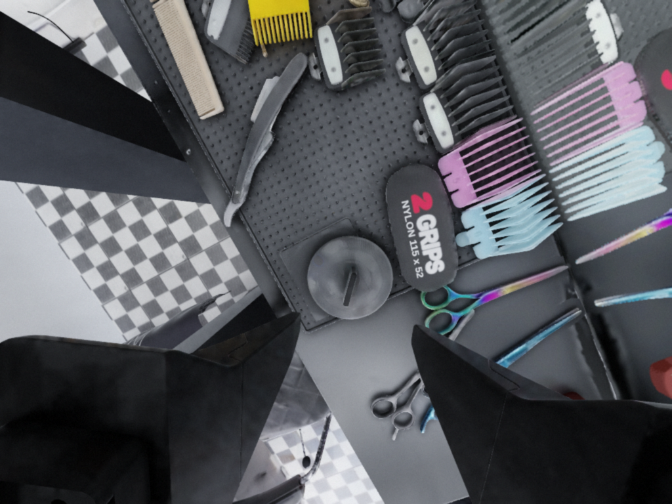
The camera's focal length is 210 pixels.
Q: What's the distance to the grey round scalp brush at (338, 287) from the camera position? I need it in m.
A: roughly 0.183 m
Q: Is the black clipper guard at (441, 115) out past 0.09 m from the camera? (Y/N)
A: Y
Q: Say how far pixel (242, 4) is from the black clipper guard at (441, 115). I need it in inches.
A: roughly 7.1 in
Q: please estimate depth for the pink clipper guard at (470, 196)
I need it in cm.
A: roughly 17.9 cm
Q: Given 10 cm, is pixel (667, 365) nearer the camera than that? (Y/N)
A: N
